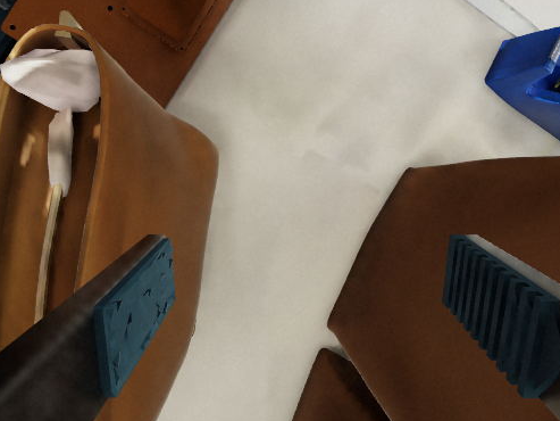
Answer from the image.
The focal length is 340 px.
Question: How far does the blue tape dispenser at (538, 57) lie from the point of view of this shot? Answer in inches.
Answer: 16.3 inches, roughly.

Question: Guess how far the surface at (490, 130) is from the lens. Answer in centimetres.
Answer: The camera is 50.0 centimetres from the surface at (490, 130).

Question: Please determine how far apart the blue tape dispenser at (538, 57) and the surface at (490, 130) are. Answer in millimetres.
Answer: About 113 millimetres.

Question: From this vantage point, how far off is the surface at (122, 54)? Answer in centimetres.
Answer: The depth is 84.0 centimetres.

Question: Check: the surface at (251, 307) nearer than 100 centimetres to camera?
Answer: Yep.

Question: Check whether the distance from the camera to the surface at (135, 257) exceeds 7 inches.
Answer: Nope.

